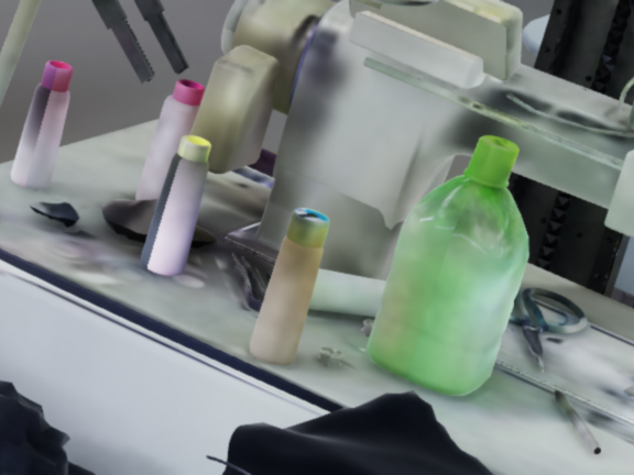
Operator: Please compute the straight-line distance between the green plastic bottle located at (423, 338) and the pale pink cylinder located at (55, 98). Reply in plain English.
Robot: ~0.41m
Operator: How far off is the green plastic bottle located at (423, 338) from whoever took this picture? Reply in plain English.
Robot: 2.61m.
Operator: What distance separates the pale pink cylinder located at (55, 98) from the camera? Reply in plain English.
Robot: 2.79m from the camera.
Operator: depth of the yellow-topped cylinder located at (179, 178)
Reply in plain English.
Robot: The depth is 2.68m.
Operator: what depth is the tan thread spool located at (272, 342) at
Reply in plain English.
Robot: The depth is 2.58m.
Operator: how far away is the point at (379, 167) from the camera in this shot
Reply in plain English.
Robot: The depth is 2.79m.
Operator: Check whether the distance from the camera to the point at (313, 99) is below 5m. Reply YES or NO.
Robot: YES.
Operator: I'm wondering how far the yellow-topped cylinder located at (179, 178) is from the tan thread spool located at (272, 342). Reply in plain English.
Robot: About 0.18m apart.
